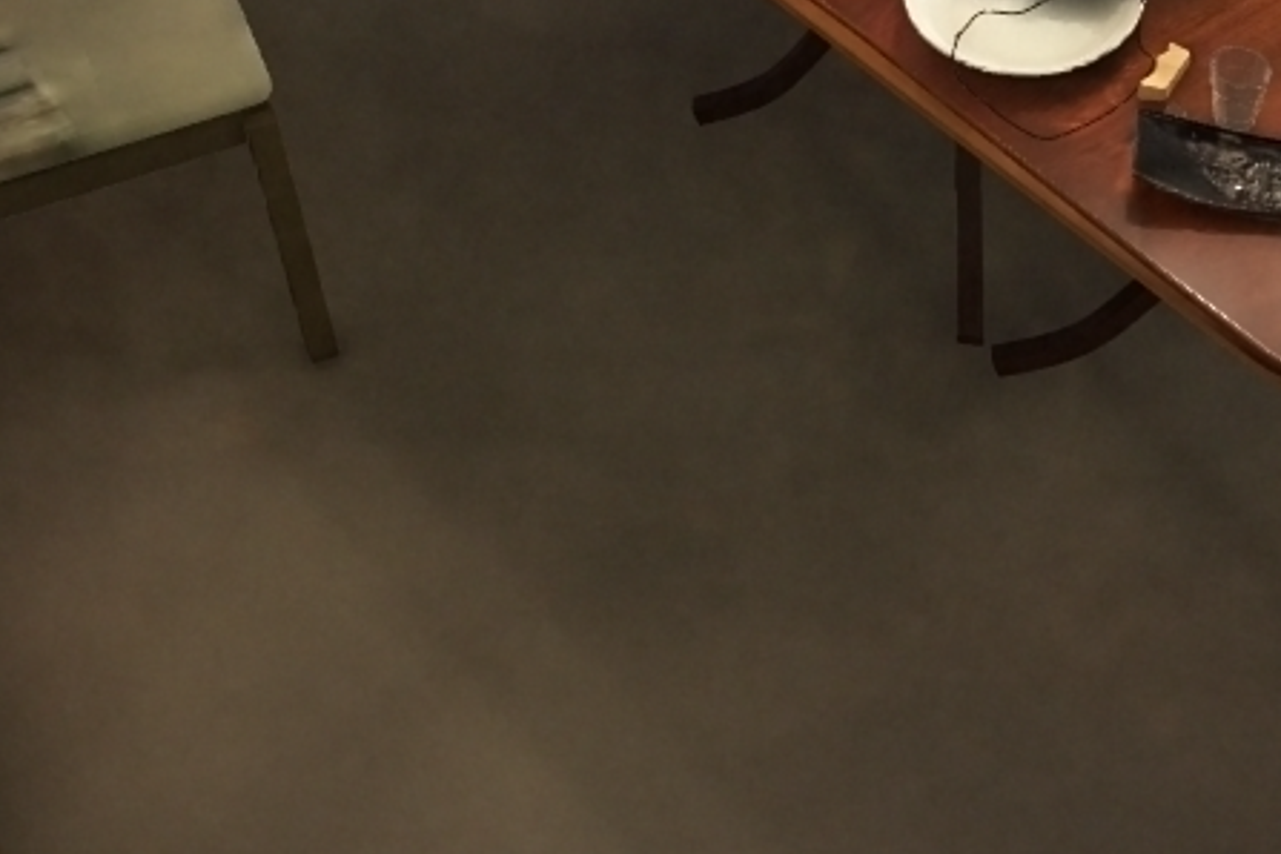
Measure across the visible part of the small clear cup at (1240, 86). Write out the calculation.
True span: about 7.4 cm
Edges: (1240, 46), (1240, 131)
Span in pixels = 131 - 46 = 85 px
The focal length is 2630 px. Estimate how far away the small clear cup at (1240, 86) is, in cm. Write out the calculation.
Distance from the camera = focal length * true span / span in pixels = 2630 * 7.4 / 85 = 229.0 cm
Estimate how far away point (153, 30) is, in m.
2.973
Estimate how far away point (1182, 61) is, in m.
2.345
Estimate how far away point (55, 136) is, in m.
2.864
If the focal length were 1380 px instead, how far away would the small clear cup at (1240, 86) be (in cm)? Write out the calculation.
Distance from the camera = focal length * true span / span in pixels = 1380 * 7.4 / 85 = 120.1 cm
